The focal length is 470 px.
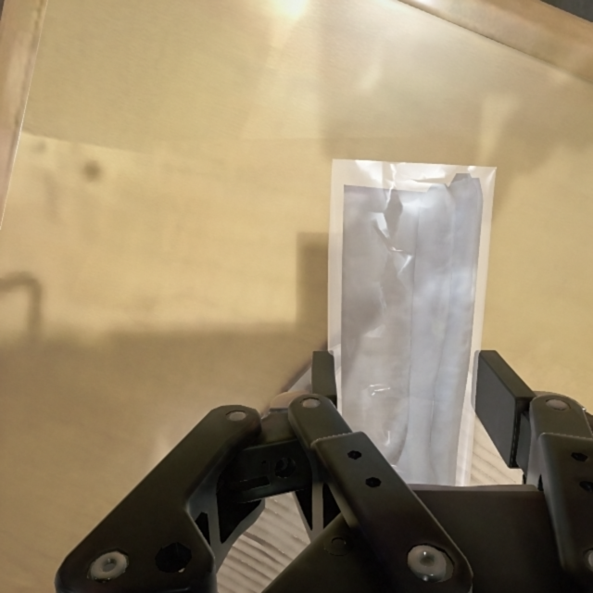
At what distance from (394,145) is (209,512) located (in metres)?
0.175

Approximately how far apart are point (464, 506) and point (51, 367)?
228mm

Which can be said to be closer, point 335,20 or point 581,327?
point 335,20

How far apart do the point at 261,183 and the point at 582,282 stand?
0.161 m

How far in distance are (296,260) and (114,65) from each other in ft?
0.393

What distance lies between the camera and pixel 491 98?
8.27 inches

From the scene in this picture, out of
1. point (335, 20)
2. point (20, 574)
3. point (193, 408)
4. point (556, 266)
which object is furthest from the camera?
point (20, 574)

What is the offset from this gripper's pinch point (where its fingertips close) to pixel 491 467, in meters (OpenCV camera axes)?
(0.061, 0.058, 0.068)

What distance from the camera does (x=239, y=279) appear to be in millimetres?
235

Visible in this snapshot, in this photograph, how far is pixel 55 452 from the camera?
26.4 centimetres

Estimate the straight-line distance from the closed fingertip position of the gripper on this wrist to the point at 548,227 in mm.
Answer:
114

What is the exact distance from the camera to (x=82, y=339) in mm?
246

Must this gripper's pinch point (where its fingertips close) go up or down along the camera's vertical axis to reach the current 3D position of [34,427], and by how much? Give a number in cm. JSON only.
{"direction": "down", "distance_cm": 4.4}

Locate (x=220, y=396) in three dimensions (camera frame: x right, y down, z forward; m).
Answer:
(-0.040, 0.053, 0.251)

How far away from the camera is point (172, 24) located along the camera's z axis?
0.207 metres

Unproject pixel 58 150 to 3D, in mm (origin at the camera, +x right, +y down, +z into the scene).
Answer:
(-111, -68, 223)

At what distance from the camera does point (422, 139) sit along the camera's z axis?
8.48 inches

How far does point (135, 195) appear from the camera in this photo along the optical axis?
22.7 cm

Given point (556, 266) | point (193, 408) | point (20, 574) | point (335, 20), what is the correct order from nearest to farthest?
point (335, 20)
point (556, 266)
point (193, 408)
point (20, 574)

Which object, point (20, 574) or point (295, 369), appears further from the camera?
point (20, 574)

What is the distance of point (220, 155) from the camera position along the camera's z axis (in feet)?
0.723

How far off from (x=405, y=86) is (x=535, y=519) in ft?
0.599

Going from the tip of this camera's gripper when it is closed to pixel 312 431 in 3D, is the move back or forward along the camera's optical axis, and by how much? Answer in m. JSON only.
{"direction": "back", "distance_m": 0.061}

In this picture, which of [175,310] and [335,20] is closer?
[335,20]

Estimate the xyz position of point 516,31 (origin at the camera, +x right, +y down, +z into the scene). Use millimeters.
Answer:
(94, -113, 203)

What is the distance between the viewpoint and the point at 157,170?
0.733 ft

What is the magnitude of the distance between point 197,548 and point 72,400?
20.6 cm
